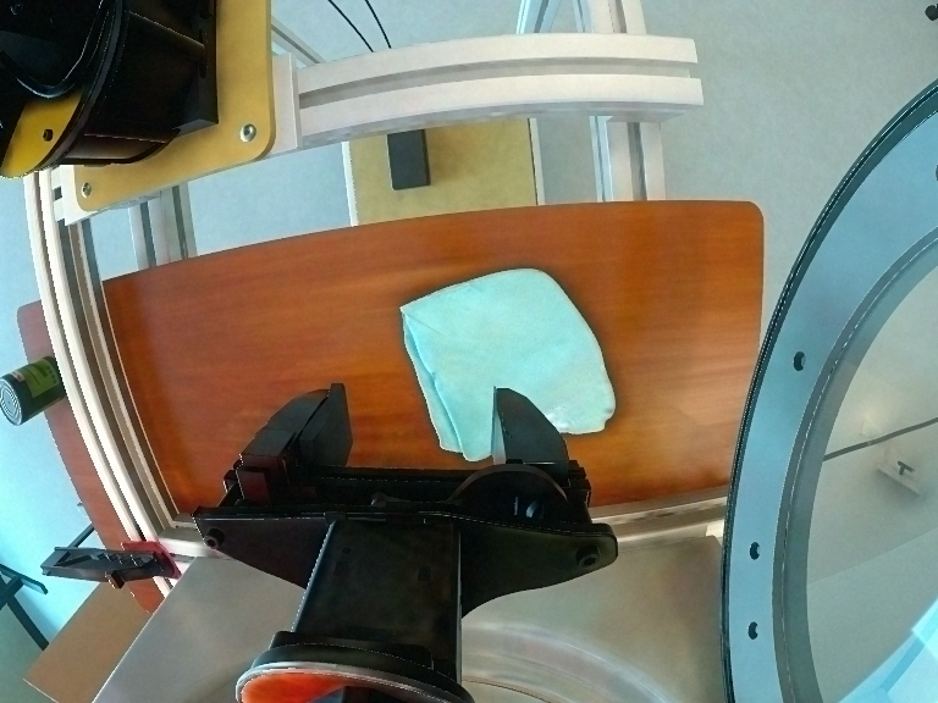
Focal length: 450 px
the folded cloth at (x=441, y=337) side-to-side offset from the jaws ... 1 mm to the right
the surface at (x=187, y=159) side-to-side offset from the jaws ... 126 mm to the left
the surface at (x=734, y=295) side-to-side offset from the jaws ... 182 mm to the right
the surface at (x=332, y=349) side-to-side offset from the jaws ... 67 mm to the left
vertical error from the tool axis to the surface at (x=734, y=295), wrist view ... 24 mm up
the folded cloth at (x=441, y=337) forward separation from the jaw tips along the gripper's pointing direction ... 102 mm
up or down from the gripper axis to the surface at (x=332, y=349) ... down
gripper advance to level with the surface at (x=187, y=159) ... 67 mm
